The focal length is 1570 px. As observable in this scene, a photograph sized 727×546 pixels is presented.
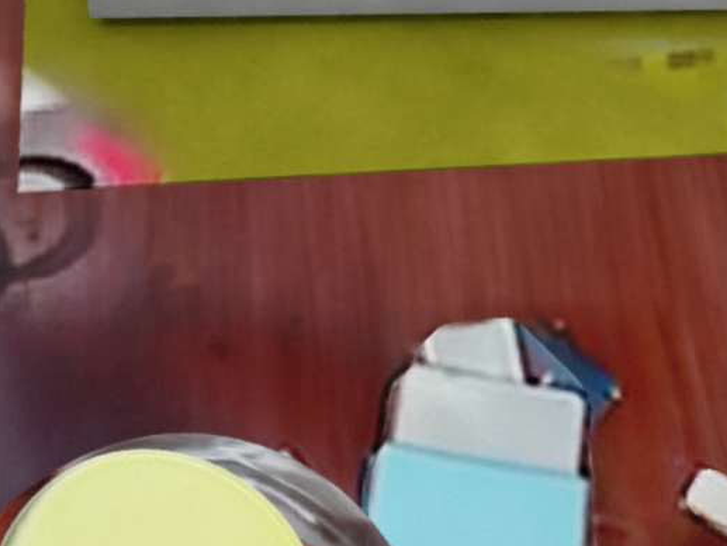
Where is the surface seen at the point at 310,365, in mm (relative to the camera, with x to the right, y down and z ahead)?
(-11, 18, 315)

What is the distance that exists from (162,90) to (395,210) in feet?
0.19

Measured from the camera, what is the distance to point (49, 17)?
1.128 feet

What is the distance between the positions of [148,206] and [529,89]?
0.288ft

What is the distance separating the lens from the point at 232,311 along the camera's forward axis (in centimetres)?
31.8

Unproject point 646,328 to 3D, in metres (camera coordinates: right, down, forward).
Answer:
(0.058, 0.012, 0.326)

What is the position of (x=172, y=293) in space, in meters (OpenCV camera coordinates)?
(-0.039, 0.004, 0.319)

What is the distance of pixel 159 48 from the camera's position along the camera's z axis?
343mm

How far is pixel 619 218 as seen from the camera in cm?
33.7

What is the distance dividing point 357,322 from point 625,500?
0.06 meters

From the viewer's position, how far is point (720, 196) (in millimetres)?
342

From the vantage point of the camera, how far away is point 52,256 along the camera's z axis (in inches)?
12.59

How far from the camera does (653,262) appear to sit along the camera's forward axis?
0.33 meters

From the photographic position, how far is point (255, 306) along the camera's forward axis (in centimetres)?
31.9

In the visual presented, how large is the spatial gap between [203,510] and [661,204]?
17.2 cm

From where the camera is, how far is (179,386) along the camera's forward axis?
31.0 centimetres
